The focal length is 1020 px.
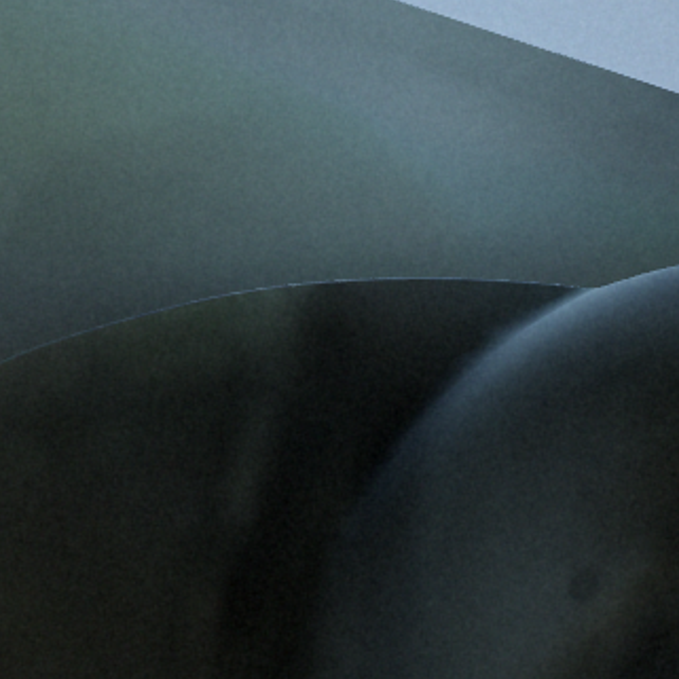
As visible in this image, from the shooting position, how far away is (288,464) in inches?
7.81

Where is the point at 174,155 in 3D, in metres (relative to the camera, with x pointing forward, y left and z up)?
(0.262, 0.039, 0.044)

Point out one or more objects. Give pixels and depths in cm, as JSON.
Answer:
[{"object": "baseball cap", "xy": [347, 593], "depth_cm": 18.3}]

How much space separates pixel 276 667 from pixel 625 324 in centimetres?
9.2

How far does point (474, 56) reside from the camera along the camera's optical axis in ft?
0.866

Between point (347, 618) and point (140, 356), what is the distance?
6.6 centimetres

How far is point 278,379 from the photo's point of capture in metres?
0.204

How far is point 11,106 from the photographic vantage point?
0.263 m

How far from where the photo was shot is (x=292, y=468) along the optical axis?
19.8 cm

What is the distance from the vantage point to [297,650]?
19.0 cm

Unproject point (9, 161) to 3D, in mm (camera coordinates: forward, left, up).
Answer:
(262, 77, 42)

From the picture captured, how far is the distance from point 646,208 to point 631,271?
17mm

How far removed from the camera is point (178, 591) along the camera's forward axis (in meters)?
0.194

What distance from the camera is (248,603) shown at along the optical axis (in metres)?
0.193
